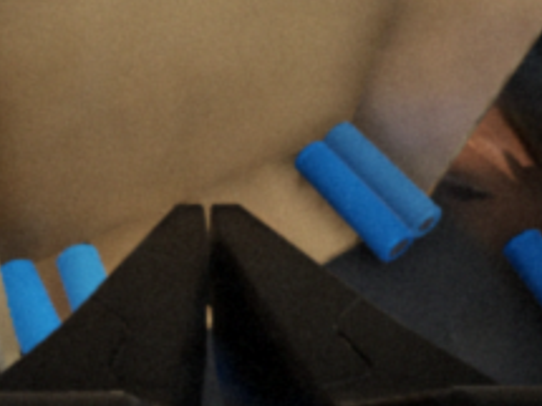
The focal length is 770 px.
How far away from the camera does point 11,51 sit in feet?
0.590

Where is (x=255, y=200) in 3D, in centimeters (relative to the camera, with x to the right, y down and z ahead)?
(-0.7, -0.1, 28.4)

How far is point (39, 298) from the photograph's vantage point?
232mm

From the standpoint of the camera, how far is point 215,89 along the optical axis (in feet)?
0.786

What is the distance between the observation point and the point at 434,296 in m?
0.272

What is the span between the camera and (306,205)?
28.5 centimetres

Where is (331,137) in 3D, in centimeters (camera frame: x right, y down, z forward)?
(2.1, -2.4, 29.2)

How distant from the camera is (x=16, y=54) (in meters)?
0.181

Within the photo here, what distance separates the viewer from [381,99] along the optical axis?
0.286 meters

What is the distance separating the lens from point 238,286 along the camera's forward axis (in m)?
0.083

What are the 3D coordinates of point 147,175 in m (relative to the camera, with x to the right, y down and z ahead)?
(-0.042, -0.009, 0.254)

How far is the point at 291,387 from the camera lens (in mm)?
65
